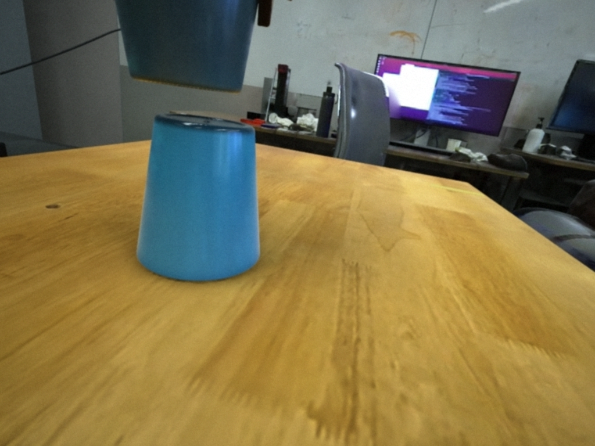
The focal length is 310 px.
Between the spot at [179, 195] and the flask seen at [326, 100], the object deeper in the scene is the flask seen at [326, 100].
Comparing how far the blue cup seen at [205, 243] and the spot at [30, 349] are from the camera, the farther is the blue cup seen at [205, 243].
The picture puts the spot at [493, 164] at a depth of 167.9 cm.
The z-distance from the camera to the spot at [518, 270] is 25.8 cm.
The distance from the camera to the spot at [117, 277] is 16.7 cm.
